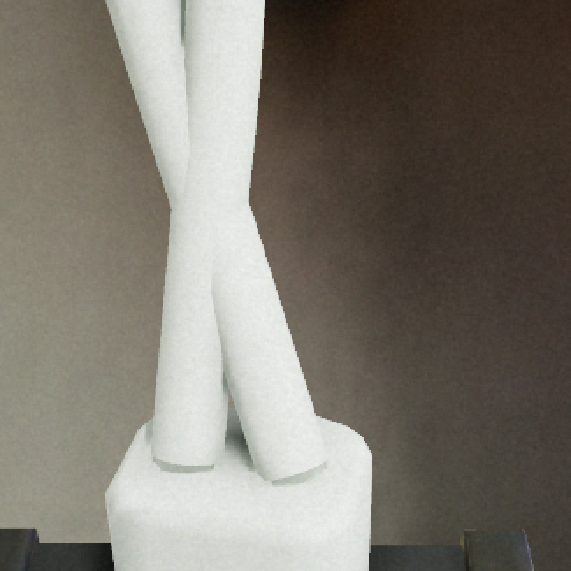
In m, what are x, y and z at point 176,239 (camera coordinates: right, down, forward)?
(-0.007, -0.003, 0.088)

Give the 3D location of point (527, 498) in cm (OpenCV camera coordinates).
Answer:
(17.8, 15.6, 104.2)

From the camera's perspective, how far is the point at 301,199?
113.7 cm

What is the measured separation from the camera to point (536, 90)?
3.770 feet

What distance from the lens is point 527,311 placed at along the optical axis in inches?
42.87

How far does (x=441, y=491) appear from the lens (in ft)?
3.44

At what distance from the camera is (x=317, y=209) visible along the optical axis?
1.13m

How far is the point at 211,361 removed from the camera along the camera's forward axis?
0.292ft

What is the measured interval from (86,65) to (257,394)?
1.13 meters

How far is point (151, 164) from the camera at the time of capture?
45.66 inches

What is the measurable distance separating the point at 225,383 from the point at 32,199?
1.09 m

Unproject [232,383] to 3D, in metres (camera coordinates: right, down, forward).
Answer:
(-0.003, 0.006, 0.089)

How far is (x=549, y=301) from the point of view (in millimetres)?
1090

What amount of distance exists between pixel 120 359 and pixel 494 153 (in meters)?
0.33

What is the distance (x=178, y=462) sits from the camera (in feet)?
0.29
